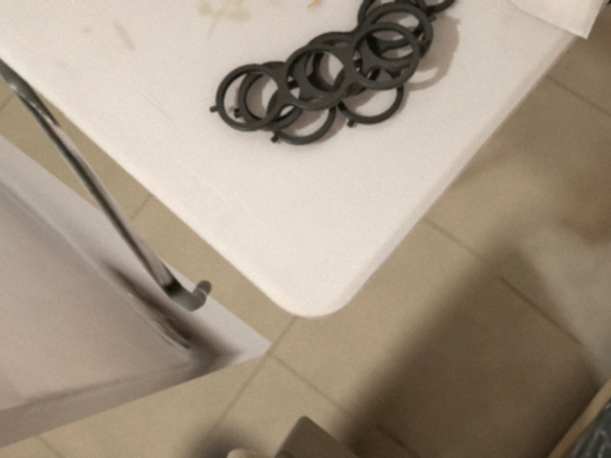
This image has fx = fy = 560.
Tell me the distance from the viewpoint to the ring strip near (373, 120). Answer in centimeters.
Answer: 43.3 cm
How far away from the viewer does the spot at (380, 83) sit, in centimeters?
Answer: 41.0 cm
What's the 3D distance the ring strip near (373, 120) to the spot at (319, 45), in centimeters?
Answer: 7.0 cm
What is the depth value of the spot at (367, 18), in centimeters?
Answer: 43.1 cm
Using depth, how far is the spot at (286, 119) from the spot at (380, 83), in centimeters?
Answer: 7.4 cm
What's the distance from my viewpoint to the spot at (269, 118), in centimeters?
Answer: 42.1 cm
